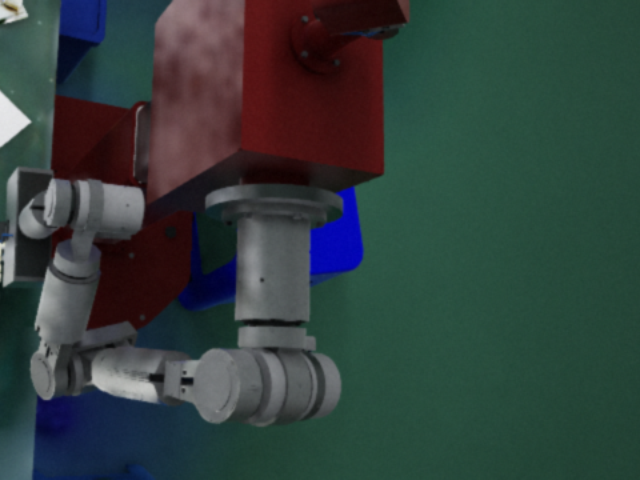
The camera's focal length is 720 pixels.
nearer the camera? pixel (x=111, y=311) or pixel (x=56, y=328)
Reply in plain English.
Between pixel (x=111, y=311) and pixel (x=56, y=328), the one closer to the camera is pixel (x=56, y=328).
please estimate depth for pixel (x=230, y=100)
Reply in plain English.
The camera is separated from pixel (x=230, y=100) by 73.7 centimetres.
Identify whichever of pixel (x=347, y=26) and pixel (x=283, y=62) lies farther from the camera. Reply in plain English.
Comparing pixel (x=283, y=62) and pixel (x=347, y=26), the more distant object is pixel (x=283, y=62).
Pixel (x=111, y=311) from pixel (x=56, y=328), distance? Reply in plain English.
Measured in 3D, the distance from pixel (x=111, y=311) to pixel (x=56, y=328) is 75.9 centimetres.
